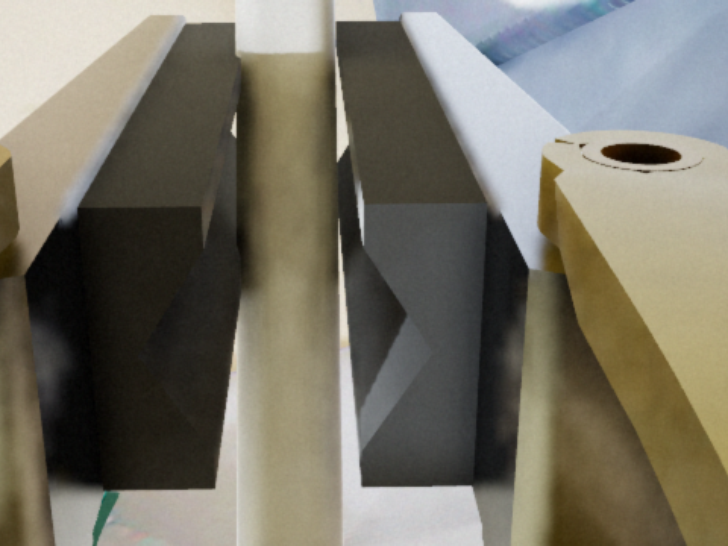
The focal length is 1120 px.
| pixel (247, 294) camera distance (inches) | 4 |
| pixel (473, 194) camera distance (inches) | 3 |
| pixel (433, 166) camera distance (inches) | 3 |
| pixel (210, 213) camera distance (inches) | 3 |
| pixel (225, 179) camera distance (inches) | 5 |
